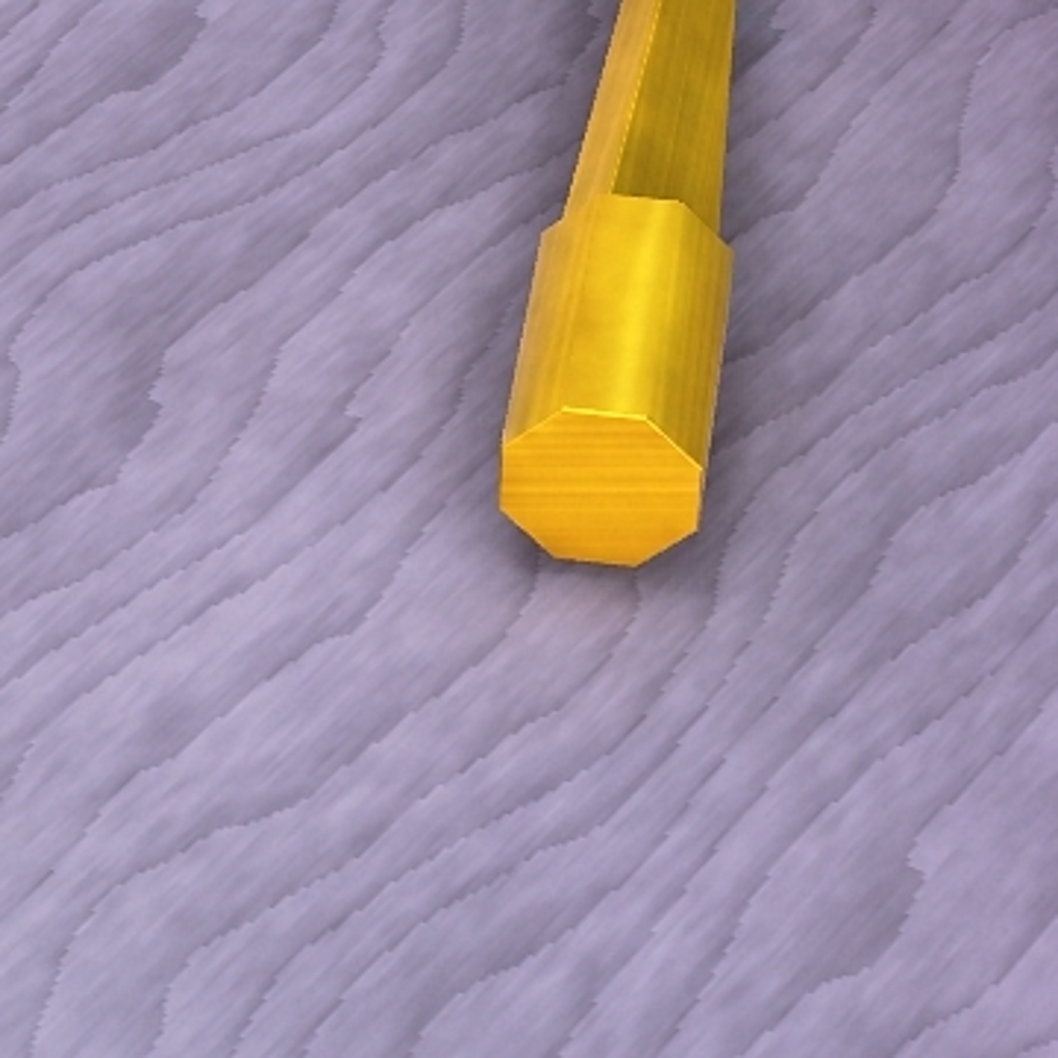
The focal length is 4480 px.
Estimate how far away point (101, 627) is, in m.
0.358
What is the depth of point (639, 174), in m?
0.376
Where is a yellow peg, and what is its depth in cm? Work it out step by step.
Location: (639, 407)
Endpoints: (535, 264), (731, 291)
Size in the image = sqrt((731 - 535)^2 + (291 - 264)^2) = 198 px
Physical size ≈ 1.6 cm
Depth = focal length * physical size / size in the image = 4480 * 1.6 / 198 = 36.2 cm
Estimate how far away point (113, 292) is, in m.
0.386
